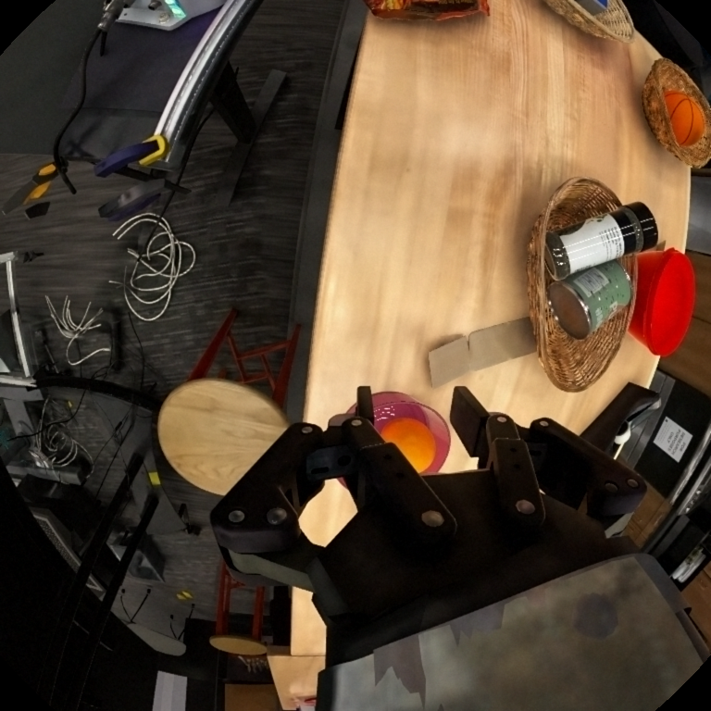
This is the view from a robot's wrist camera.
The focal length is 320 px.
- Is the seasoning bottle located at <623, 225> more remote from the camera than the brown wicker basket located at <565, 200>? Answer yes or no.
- No
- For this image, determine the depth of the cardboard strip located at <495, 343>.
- 32.2 cm
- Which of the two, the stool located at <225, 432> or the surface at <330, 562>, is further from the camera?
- The stool located at <225, 432>
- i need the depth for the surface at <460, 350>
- 31.3 cm
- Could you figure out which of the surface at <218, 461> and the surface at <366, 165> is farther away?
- The surface at <218, 461>
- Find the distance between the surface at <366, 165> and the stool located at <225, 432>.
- 61.5 cm
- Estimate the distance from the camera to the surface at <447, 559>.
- 6.1 cm
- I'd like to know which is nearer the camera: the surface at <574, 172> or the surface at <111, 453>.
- The surface at <574, 172>
